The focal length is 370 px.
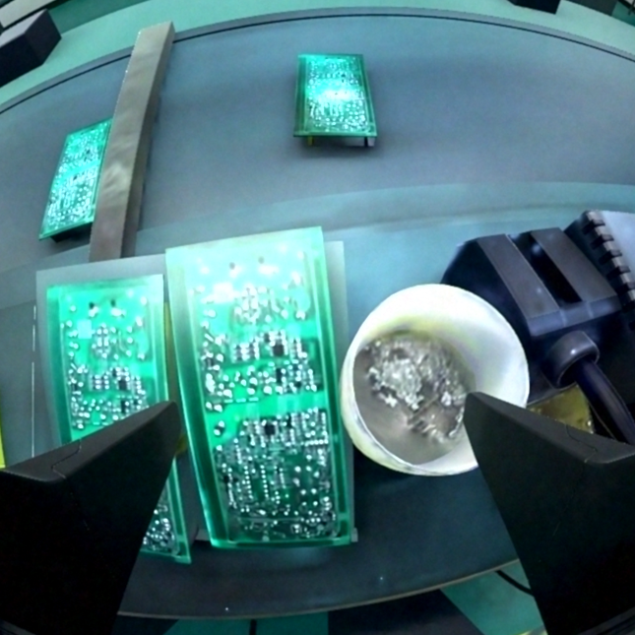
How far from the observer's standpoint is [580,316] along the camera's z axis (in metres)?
0.18

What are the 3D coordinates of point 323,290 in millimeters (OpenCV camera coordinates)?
(3, -13, 188)

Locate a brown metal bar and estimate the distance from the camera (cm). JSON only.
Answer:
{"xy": [145, 72], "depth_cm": 40.1}

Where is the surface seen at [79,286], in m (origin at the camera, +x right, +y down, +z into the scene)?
(-0.140, -0.019, 0.188)

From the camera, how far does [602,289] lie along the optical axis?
19.0 centimetres

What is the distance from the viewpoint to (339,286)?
0.698ft

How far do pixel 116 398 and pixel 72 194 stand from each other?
0.27 meters

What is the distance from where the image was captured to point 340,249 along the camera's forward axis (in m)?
0.21

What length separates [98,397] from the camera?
0.19m

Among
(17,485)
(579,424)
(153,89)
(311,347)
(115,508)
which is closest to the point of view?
(17,485)

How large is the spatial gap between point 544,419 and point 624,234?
0.693 feet

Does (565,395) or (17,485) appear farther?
(565,395)

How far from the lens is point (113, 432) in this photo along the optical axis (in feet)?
0.24

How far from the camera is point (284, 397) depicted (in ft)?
0.62

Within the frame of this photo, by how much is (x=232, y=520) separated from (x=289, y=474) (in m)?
0.05

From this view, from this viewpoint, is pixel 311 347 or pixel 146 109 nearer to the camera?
pixel 311 347

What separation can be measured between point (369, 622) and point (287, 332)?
347mm

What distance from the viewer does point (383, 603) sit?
13.86 inches

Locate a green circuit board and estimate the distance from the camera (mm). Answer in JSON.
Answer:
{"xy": [241, 422], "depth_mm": 188}
